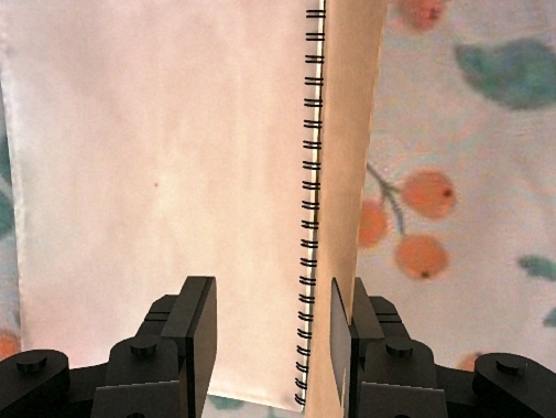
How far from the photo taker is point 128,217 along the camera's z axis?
0.959 feet

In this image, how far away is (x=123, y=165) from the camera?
0.938 ft

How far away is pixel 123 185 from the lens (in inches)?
11.35

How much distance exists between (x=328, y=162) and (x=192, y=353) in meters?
0.07

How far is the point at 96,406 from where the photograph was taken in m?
0.09

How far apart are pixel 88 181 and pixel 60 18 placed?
0.238ft

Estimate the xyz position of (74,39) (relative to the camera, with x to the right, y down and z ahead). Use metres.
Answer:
(-0.089, -0.074, 0.275)

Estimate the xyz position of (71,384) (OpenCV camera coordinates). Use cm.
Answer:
(-3.7, 3.1, 11.2)

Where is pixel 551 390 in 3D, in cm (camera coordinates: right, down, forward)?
(4.4, 2.9, 10.1)

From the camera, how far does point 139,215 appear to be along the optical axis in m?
0.29

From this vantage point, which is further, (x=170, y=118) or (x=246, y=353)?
(x=246, y=353)

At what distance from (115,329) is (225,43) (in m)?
0.15

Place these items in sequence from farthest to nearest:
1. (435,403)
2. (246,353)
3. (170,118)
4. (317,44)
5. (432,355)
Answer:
(246,353)
(170,118)
(317,44)
(432,355)
(435,403)

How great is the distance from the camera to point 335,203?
155mm

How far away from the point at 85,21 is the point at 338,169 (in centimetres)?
17.2

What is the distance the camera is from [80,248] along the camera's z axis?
30.1 centimetres

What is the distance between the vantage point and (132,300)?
30.4 cm

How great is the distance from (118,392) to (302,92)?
0.597 ft

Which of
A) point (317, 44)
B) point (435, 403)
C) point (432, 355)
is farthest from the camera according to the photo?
point (317, 44)

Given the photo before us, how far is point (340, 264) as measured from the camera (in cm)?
14.4

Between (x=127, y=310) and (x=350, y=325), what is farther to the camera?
(x=127, y=310)

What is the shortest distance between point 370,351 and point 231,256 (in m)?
0.17
